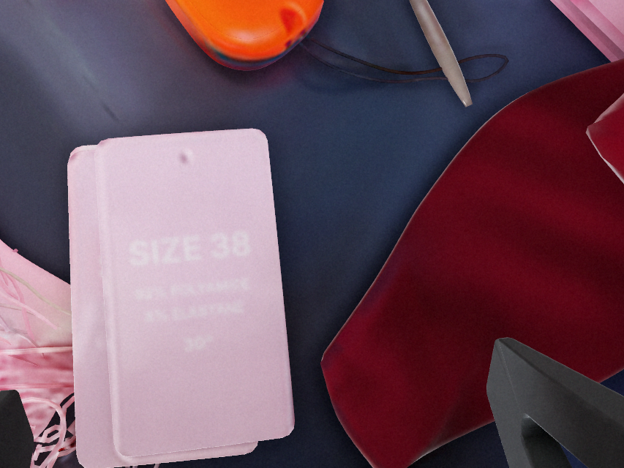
- true distance the point at (579, 270) to the point at (597, 98): 5.6 centimeters.
- distance camera to the point at (579, 270): 19.4 centimeters.
- Euclidean the point at (501, 57)–the point at (241, 140): 10.5 centimeters.
- 3D dist the point at (77, 360) to the point at (137, 232): 3.8 centimeters.
- z offset the point at (501, 57) from the point at (77, 360): 5.6 centimeters.
